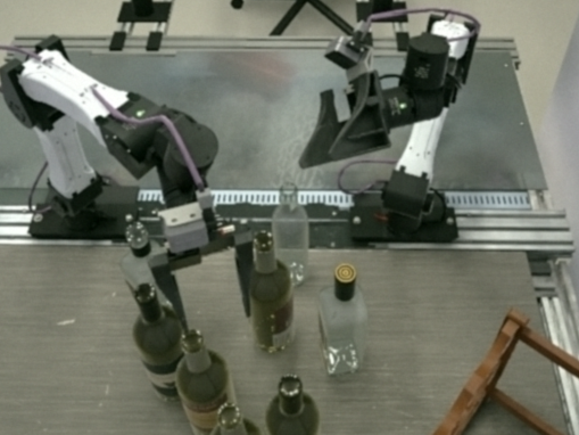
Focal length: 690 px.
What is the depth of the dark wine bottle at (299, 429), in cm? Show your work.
Actual size ≈ 7.1 cm
Opposite edges: (265, 429), (320, 429)
Apparent size = 320 - 265 = 55 px
Depth = focal length · actual size / apparent size = 690 · 7.1 / 55 = 89.1 cm
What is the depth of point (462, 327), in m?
1.173
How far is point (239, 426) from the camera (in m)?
0.804
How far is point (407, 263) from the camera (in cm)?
125.9
